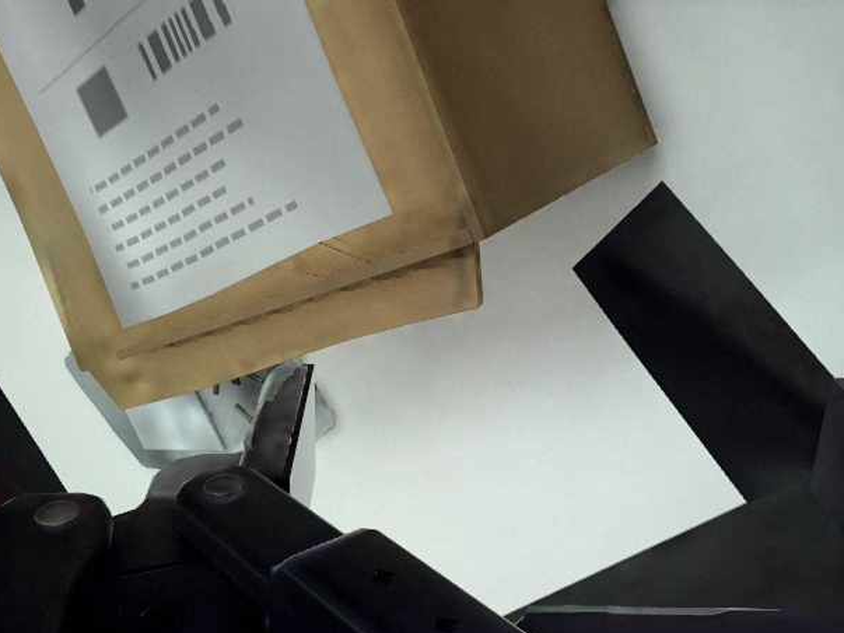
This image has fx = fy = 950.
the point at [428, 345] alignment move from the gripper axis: left 1.5 cm, then down 9.4 cm
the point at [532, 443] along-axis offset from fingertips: 21.1 cm
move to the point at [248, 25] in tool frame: left 7.2 cm, then up 5.4 cm, then forward 13.3 cm
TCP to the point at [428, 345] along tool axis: 24.6 cm
